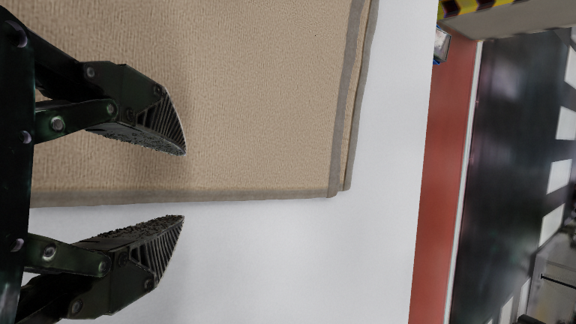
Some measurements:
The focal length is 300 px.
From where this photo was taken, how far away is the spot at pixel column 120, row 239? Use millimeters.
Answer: 137
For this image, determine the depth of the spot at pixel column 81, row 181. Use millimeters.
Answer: 196
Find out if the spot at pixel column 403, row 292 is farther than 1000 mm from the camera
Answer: no
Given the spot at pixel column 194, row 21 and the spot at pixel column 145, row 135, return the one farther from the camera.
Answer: spot at pixel column 194, row 21
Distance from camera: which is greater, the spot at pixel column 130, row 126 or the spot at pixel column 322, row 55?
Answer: spot at pixel column 322, row 55
